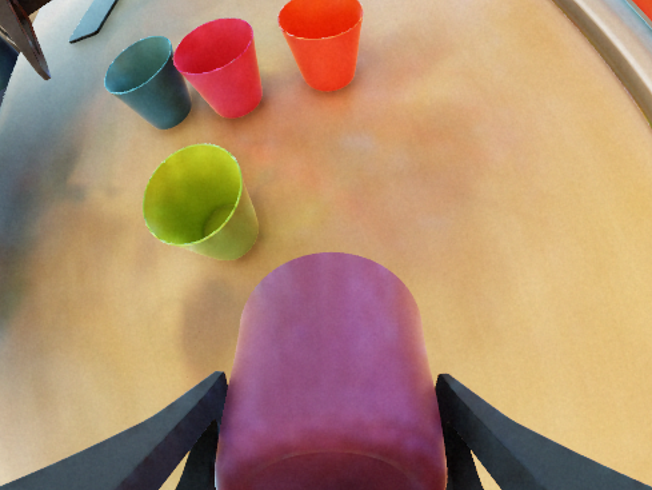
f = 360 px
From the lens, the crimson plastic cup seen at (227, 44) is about 316 mm away.
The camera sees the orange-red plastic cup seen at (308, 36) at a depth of 329 mm.
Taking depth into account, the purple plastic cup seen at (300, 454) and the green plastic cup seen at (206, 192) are 262 mm apart.
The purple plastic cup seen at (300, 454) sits 63 mm from the camera.
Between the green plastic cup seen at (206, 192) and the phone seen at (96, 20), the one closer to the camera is the green plastic cup.
